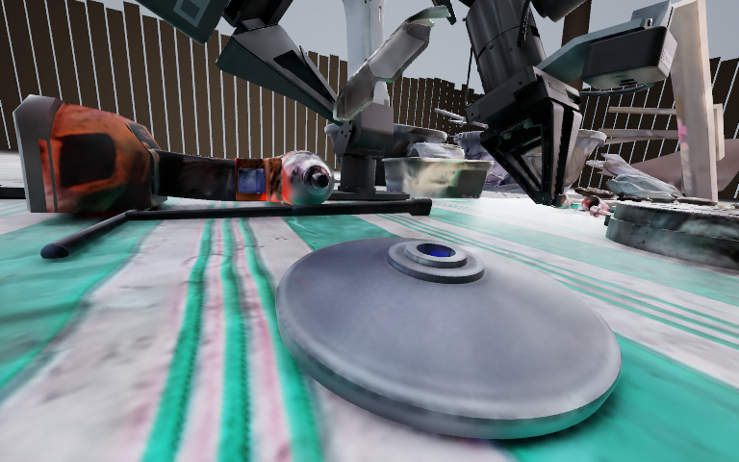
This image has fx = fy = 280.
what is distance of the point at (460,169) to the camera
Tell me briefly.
Depth: 588 millimetres.
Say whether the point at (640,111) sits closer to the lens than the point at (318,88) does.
No.
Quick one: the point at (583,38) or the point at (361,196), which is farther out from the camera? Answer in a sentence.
It's the point at (361,196).
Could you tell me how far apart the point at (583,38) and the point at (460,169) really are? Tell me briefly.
Looks like 388 millimetres.
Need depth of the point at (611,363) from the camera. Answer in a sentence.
The point at (611,363) sits about 71 millimetres away.
